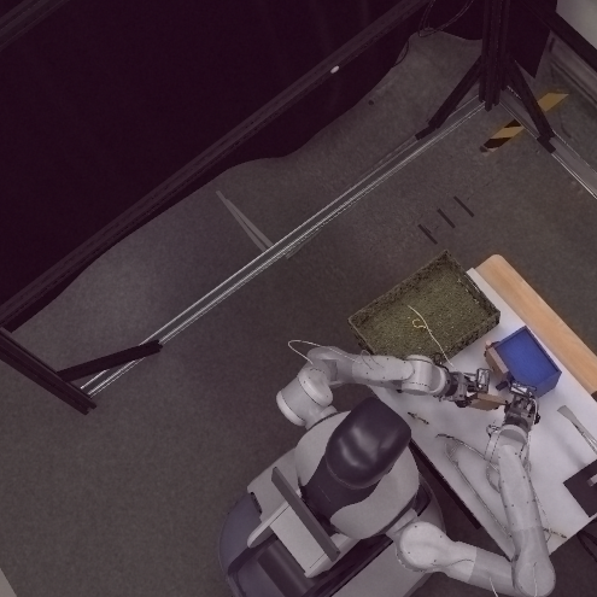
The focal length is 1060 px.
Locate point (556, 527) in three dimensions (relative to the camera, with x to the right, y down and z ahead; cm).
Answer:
(73.9, 65.6, 312.8)

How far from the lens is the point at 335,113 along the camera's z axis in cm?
419.6

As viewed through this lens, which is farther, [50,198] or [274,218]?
[274,218]

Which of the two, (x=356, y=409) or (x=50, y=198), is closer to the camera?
(x=356, y=409)

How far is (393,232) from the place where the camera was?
4.155 metres

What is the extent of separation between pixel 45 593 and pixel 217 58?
204.4cm

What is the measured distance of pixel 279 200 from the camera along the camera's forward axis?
426.3 centimetres

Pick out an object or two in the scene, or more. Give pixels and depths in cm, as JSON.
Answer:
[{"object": "blue box", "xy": [514, 350], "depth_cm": 314.4}]

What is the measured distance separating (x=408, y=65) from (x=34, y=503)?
229.0cm

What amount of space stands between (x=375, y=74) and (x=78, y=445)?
1866mm

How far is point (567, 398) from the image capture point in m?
3.238

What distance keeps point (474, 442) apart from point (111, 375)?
1.536 metres

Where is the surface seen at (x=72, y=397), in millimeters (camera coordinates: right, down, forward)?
(-839, 368, 3937)

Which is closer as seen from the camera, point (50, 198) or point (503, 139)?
point (50, 198)

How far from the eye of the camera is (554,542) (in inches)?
122.66

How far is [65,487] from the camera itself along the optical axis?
4.030m

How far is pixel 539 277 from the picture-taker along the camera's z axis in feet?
13.188

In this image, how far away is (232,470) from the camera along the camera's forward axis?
3961 millimetres
